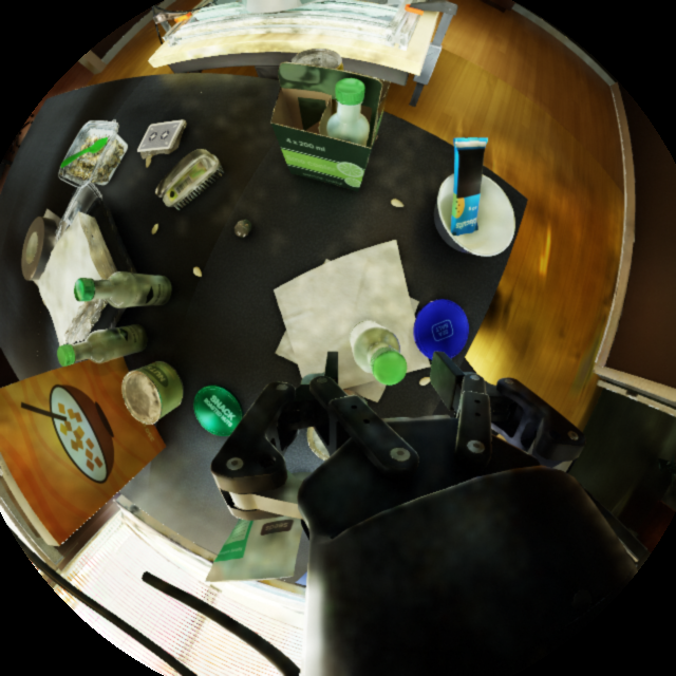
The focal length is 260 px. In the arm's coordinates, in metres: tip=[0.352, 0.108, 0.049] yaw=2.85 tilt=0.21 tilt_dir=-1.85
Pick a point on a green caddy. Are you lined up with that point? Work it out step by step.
Green caddy: at (315, 153)
Spot straight below the gripper: (381, 356)
Gap right in the image ≈ -0.059 m
Gap up in the image ≈ 0.214 m
Image right, in the arm's axes = (cos(yaw), sin(yaw)) = (cos(2.85), sin(2.85)) = (-0.958, 0.287)
Image up, in the arm's axes = (-sin(yaw), cos(yaw)) = (-0.287, -0.958)
Move = gap right × image right + gap up × image up = -0.059 × (-0.958, 0.287) + 0.214 × (-0.287, -0.958) = (-0.005, -0.222) m
Goal = tip + move = (0.352, 0.108) + (-0.005, -0.222) = (0.347, -0.114) m
Length of the move = √((-0.005)² + (-0.222)²) = 0.222 m
Lined up (within 0.02 m)? 0.222 ≥ 0.02, so no
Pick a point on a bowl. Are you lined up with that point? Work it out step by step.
Bowl: at (492, 203)
Spot straight below the gripper: (381, 356)
Gap right in the image ≈ 0.180 m
Gap up in the image ≈ 0.183 m
Image right, in the arm's axes = (cos(yaw), sin(yaw)) = (cos(2.85), sin(2.85)) = (-0.958, 0.287)
Image up, in the arm's axes = (-sin(yaw), cos(yaw)) = (-0.287, -0.958)
Move = gap right × image right + gap up × image up = 0.180 × (-0.958, 0.287) + 0.183 × (-0.287, -0.958) = (-0.225, -0.124) m
Goal = tip + move = (0.352, 0.108) + (-0.225, -0.124) = (0.127, -0.016) m
Length of the move = √((-0.225)² + (-0.124)²) = 0.257 m
Lined up (within 0.02 m)? 0.257 ≥ 0.02, so no
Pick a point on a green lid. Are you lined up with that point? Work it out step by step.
Green lid: at (217, 411)
Spot straight below the gripper: (381, 356)
Gap right in the image ≈ -0.218 m
Gap up in the image ≈ -0.127 m
Image right, in the arm's axes = (cos(yaw), sin(yaw)) = (cos(2.85), sin(2.85)) = (-0.958, 0.287)
Image up, in the arm's axes = (-sin(yaw), cos(yaw)) = (-0.287, -0.958)
Move = gap right × image right + gap up × image up = -0.218 × (-0.958, 0.287) + (-0.127) × (-0.287, -0.958) = (0.245, 0.059) m
Goal = tip + move = (0.352, 0.108) + (0.245, 0.059) = (0.597, 0.167) m
Length of the move = √(0.245² + 0.059²) = 0.252 m
Lined up (within 0.02 m)? 0.252 ≥ 0.02, so no
